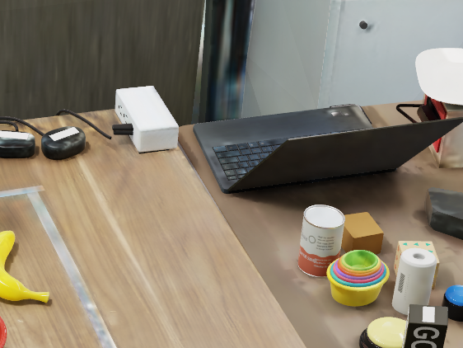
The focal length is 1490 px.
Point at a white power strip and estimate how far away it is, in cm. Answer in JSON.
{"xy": [142, 104], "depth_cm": 251.9}
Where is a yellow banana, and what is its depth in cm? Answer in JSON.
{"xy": [2, 242], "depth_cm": 220.6}
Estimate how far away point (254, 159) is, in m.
2.56
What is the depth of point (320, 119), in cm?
267.6
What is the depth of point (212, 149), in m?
2.58
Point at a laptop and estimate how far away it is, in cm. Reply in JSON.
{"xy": [349, 128], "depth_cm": 265.4}
